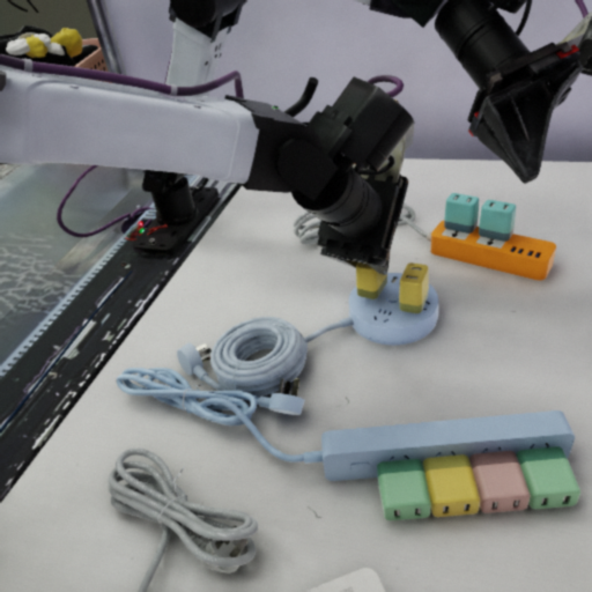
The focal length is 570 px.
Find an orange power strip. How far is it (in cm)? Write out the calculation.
Location: (522, 248)
Edge pixels: (429, 233), (552, 263)
Span in the image = sqrt((552 - 429)^2 + (263 - 233)^2) = 127 px
Actual span: about 16.5 cm
Distance from the camera = focal length * actual span / span in the image = 570 * 16.5 / 127 = 74.1 cm
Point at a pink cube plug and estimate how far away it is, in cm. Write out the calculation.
Location: (503, 482)
Edge pixels: (494, 452), (507, 510)
Span in the image = sqrt((507 - 494)^2 + (510 - 452)^2) = 59 px
Actual span: about 5.0 cm
Distance from the camera = focal length * actual span / span in the image = 570 * 5.0 / 59 = 48.3 cm
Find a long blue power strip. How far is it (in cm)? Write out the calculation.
Location: (350, 451)
Edge pixels: (304, 458), (573, 434)
Span in the image = sqrt((573 - 304)^2 + (458 - 434)^2) = 270 px
Actual span: about 24.2 cm
Distance from the camera = focal length * actual span / span in the image = 570 * 24.2 / 270 = 51.1 cm
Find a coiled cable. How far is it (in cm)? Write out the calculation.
Location: (254, 378)
Edge pixels: (201, 379), (305, 338)
Span in the image = sqrt((305 - 201)^2 + (379 - 338)^2) = 112 px
Actual span: about 12.9 cm
Distance from the camera = focal length * actual span / span in the image = 570 * 12.9 / 112 = 65.7 cm
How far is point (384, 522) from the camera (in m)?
0.510
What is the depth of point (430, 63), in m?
0.992
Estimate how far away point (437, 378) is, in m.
0.635
